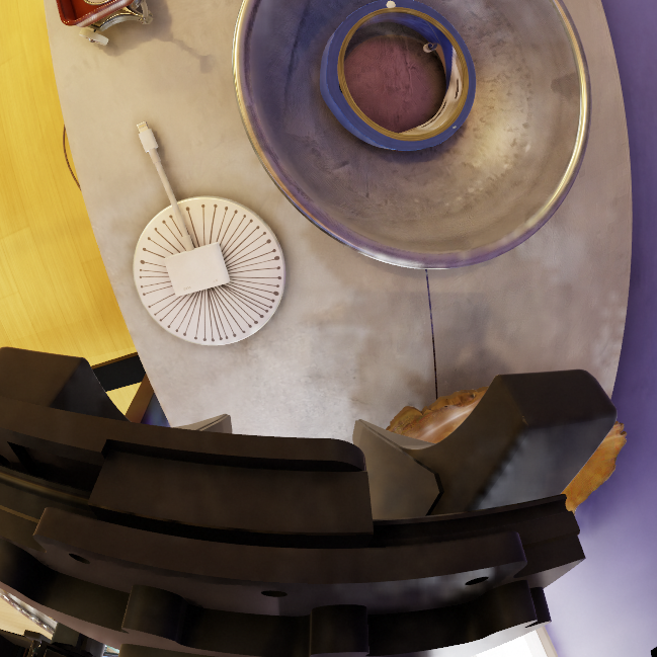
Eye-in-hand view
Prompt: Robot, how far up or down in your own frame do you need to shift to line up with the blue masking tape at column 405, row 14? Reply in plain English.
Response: Viewed through the wrist-mounted camera, the blue masking tape at column 405, row 14 is displaced vertically from the gripper's boresight by 17.4 cm up.

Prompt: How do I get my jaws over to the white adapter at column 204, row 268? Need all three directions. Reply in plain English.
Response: The move that takes the tool tip to the white adapter at column 204, row 268, in its own frame, is 5.9 cm left, 1.7 cm up and 10.7 cm forward.

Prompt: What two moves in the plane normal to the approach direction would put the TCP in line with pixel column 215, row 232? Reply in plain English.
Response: You point straight at pixel column 215, row 232 after moving 5.4 cm left and 3.6 cm up.

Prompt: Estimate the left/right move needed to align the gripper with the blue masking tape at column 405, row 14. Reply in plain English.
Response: Centering the tool tip on the blue masking tape at column 405, row 14 calls for a sideways translation of 6.1 cm right.

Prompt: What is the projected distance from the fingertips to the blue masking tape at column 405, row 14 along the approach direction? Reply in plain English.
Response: Only counting the approach direction, the blue masking tape at column 405, row 14 is forward of the fingertip plane by 13.6 cm.

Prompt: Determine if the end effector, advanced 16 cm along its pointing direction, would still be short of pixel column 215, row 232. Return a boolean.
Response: False

